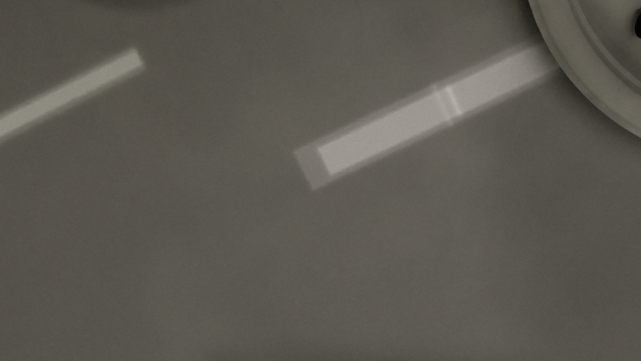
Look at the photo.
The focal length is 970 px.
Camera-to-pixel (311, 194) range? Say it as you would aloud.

thirty-two centimetres

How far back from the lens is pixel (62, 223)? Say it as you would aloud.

thirty-two centimetres

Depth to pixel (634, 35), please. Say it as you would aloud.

thirty-one centimetres

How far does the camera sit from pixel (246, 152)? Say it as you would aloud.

thirty-two centimetres

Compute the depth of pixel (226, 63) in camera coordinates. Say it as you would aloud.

thirty-one centimetres

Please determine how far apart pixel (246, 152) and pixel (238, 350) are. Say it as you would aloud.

seven centimetres

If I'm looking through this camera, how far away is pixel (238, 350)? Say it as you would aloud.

thirty-four centimetres

